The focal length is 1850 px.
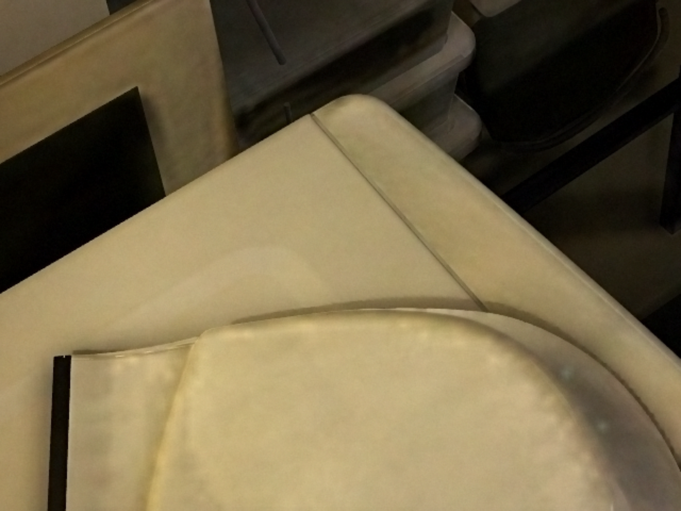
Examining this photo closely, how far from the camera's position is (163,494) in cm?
57.7

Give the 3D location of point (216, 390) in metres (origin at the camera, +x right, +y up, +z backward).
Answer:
(-0.040, -0.043, -0.592)

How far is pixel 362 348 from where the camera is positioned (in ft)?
1.915

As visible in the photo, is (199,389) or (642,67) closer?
(199,389)

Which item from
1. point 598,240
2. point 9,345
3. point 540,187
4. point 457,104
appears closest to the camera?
point 9,345

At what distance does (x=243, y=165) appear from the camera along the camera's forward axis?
0.675m

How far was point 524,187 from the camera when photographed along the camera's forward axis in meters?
1.638

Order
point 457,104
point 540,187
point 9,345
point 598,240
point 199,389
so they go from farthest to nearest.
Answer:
point 598,240 > point 540,187 > point 457,104 > point 9,345 > point 199,389

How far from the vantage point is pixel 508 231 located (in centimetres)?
64.9

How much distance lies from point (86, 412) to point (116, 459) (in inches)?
0.82

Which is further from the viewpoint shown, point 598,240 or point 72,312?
point 598,240

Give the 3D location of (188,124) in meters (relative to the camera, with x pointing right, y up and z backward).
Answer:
(-0.068, 0.059, -0.834)

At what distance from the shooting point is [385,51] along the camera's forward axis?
4.508ft

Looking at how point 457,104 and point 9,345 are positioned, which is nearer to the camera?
point 9,345

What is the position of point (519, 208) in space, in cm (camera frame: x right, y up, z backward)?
(15.9, 4.2, -164.2)

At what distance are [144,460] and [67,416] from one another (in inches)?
1.22

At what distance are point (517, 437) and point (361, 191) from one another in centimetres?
14.4

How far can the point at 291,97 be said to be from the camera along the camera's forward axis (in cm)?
134.2

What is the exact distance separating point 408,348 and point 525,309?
0.067 m

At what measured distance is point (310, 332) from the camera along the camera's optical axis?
59.3 cm

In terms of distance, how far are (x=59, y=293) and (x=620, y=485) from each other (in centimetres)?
21.8

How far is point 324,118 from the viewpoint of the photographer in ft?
2.243

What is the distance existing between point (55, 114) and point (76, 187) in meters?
0.049
